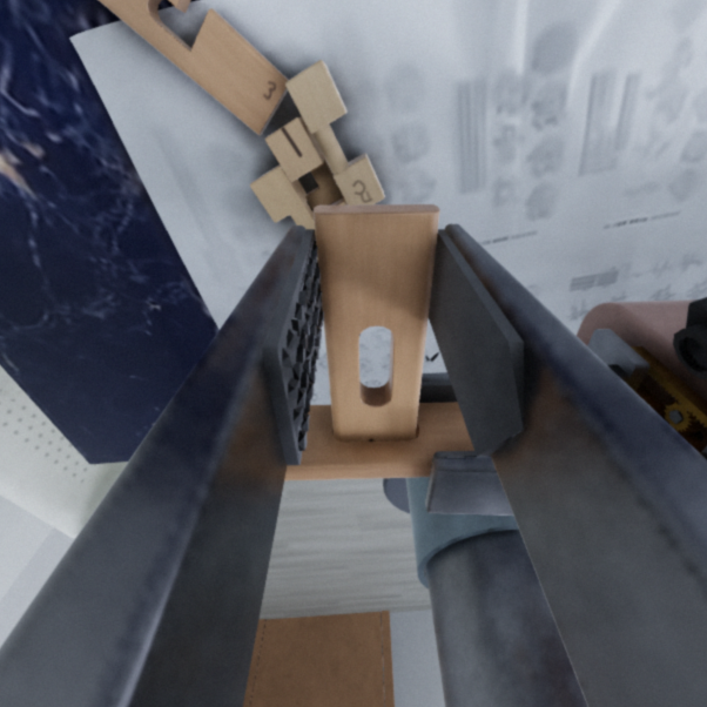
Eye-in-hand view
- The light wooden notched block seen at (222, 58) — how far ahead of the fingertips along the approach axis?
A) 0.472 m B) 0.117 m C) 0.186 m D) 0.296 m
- B)
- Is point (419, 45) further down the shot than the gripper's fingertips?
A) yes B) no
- B)
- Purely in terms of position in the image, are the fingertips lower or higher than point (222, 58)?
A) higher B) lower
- B)
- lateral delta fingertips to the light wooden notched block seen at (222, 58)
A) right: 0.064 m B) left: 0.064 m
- B)
